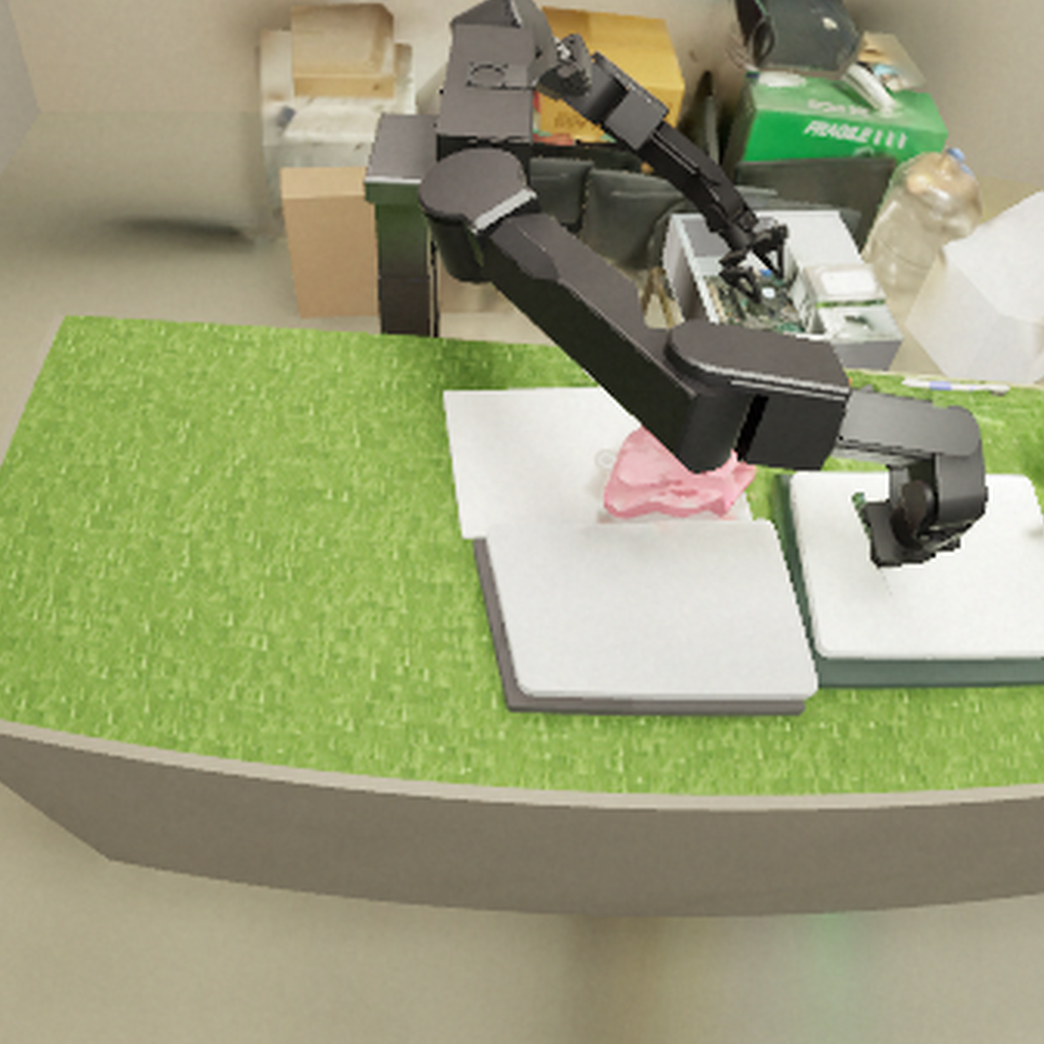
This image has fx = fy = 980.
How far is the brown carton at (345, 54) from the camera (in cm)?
253.2
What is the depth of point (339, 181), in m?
2.112
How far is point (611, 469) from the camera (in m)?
1.182
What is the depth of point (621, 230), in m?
2.426
